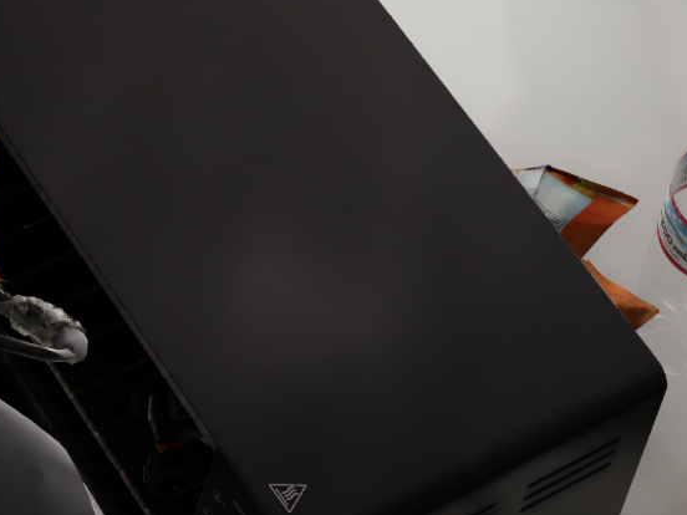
(1) For this photo, is pixel (607, 25) or pixel (458, 419) closer to the camera?
Solution: Pixel (458, 419)
(2) How far is pixel (622, 120) from where the picture was taken? Report lengths in meters.
Solution: 1.82 meters
(3) What is the direct line distance between pixel (581, 302) and pixel (458, 419)? Report lengths in meters.
Solution: 0.09 meters
(4) Need depth of pixel (300, 407) from the camera. Report lengths in meters.
Solution: 1.46 meters
(5) If you stretched a string from pixel (607, 25) straight to pixel (499, 167), how long would it be? Report lengths in meters.
Solution: 0.33 meters
(6) What's the depth to pixel (499, 167)? Report lengths in meters.
Solution: 1.54 meters
